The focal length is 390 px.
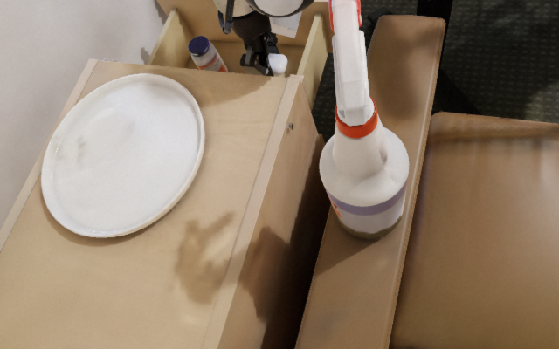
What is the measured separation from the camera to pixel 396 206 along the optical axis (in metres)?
0.404

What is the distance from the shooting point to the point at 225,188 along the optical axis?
1.742 ft

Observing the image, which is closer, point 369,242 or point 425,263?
point 369,242

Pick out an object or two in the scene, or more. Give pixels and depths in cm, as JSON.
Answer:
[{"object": "white spray bottle", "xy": [354, 179], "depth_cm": 35.2}, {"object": "white plate", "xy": [136, 134], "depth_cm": 59.5}]

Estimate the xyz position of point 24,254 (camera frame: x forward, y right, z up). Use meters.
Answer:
(0.570, -0.369, -0.116)

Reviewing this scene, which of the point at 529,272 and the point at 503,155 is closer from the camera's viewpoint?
the point at 529,272

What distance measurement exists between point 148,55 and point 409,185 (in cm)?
76.3

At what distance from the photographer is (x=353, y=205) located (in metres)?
0.372

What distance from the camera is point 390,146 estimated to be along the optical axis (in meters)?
0.354

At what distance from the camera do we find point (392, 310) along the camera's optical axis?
1.524 feet

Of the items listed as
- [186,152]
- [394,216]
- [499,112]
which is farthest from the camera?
[499,112]

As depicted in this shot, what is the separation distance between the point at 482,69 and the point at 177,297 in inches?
49.31

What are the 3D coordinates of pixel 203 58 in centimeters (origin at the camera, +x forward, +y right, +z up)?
(77.4, -15.0, 22.8)

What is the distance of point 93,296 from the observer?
1.696 feet

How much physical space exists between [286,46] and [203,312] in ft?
1.919

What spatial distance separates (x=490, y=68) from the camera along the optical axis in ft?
4.275

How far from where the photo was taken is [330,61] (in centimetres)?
147.4

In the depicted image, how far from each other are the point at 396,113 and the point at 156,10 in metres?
0.727
